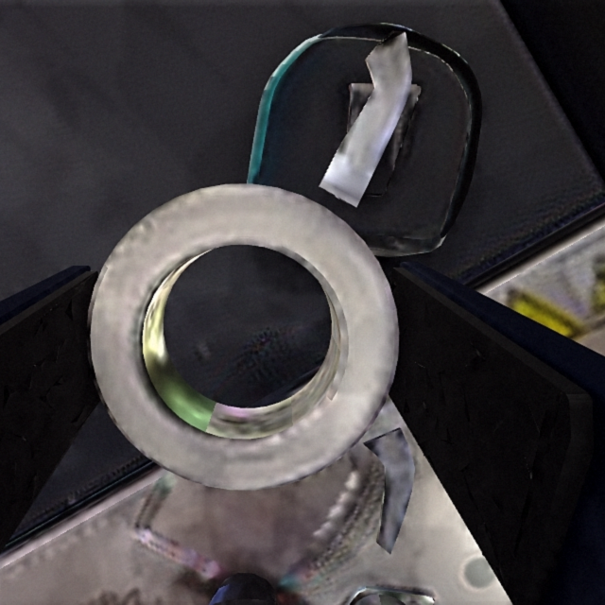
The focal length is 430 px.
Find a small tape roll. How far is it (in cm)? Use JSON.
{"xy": [354, 277], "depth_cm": 7.5}
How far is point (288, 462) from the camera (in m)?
0.080
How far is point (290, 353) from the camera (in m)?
0.187
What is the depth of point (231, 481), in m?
0.081
